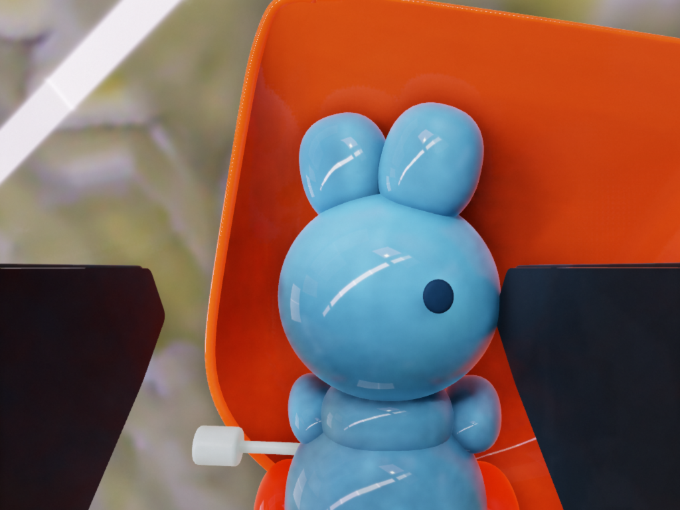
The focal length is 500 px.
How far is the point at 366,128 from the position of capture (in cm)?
9.0

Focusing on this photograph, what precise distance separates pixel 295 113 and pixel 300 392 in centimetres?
5.5

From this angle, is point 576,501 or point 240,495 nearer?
point 576,501

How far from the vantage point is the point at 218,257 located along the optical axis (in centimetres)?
10.6

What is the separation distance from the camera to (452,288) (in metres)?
0.076

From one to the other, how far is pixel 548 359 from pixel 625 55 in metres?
0.054

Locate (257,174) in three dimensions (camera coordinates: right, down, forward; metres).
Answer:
(-0.017, -0.017, 0.105)

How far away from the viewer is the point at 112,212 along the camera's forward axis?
0.463 feet

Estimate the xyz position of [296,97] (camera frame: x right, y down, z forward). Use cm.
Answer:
(-0.9, -3.1, 9.9)

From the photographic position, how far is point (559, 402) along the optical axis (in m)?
0.064

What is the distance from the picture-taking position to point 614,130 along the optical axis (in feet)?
0.297

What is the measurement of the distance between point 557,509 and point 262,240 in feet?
0.298

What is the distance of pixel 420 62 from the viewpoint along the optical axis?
9.1 centimetres

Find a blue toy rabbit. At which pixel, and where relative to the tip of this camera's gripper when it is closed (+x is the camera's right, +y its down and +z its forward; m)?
(380,228), offset (0.008, -0.010, -0.006)

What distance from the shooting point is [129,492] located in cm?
15.4

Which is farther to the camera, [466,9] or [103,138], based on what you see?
[103,138]

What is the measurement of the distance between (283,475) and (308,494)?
0.016 m

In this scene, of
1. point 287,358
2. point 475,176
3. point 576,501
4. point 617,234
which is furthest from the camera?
point 287,358
